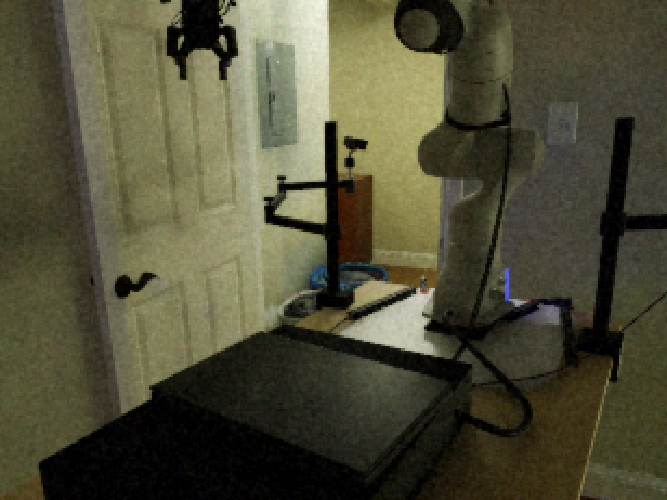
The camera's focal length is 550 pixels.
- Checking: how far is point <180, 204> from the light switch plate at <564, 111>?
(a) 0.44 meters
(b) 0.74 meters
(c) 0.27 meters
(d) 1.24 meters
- (d) 1.24 meters
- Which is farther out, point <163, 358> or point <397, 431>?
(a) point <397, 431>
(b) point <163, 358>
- (b) point <163, 358>
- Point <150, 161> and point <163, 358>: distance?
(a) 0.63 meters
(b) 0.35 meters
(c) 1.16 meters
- (a) 0.63 meters
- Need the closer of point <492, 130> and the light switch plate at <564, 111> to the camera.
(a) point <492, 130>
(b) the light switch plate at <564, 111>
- (a) point <492, 130>
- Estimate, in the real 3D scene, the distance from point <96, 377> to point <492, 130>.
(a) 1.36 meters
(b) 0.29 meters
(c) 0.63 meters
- (a) 1.36 meters
